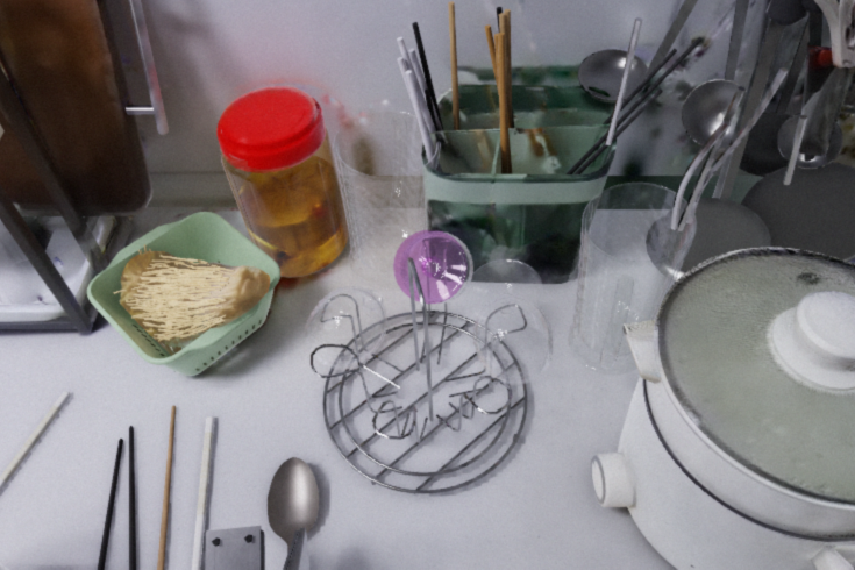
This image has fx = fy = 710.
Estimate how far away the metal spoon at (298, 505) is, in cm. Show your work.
Real span ≈ 3.6 cm
Opposite edges: (267, 505), (318, 505)
Span in pixels = 318 - 267 = 51 px
Depth = focal length · real span / span in pixels = 710 · 3.6 / 51 = 50.1 cm
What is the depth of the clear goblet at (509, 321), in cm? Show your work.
Real span ≈ 5.3 cm
Opposite edges: (473, 329), (545, 314)
Span in pixels = √((545 - 473)² + (329 - 314)²) = 74 px
Depth = focal length · real span / span in pixels = 710 · 5.3 / 74 = 50.9 cm
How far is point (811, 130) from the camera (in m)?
0.493
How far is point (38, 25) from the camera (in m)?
0.529
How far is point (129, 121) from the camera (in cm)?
57.8
